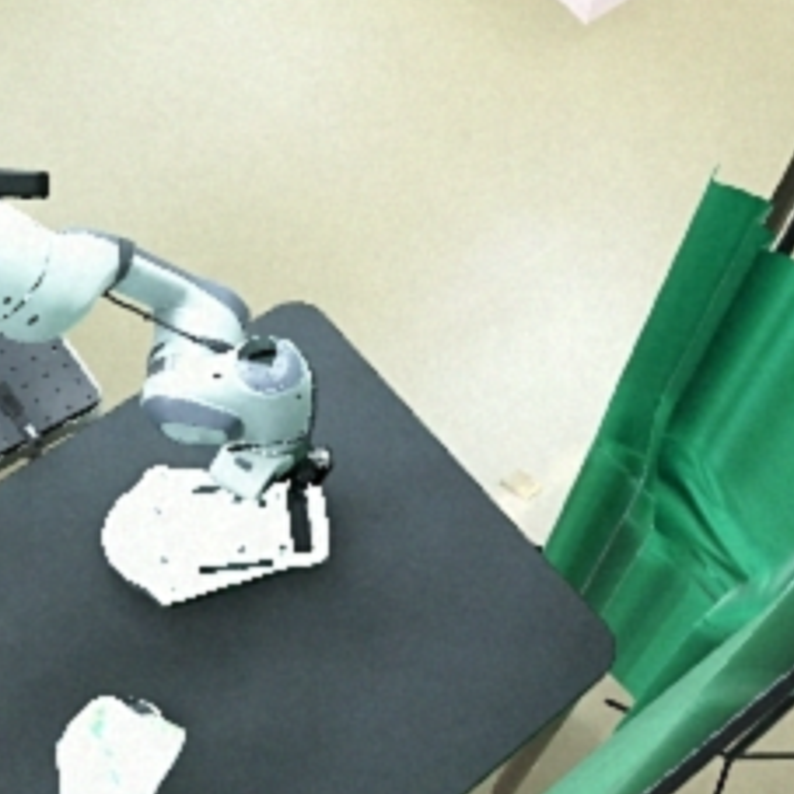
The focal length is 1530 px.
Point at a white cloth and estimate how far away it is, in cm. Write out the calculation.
Location: (134, 753)
Edges: (63, 735), (157, 789)
Apparent span = √((157 − 63)² + (789 − 735)²) = 108 px
Real span ≈ 11.9 cm
Depth = focal length × real span ÷ apparent span = 1530 × 11.9 ÷ 108 = 168.6 cm
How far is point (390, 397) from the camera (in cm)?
213.3
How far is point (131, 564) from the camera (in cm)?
193.2
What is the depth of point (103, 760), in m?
1.654
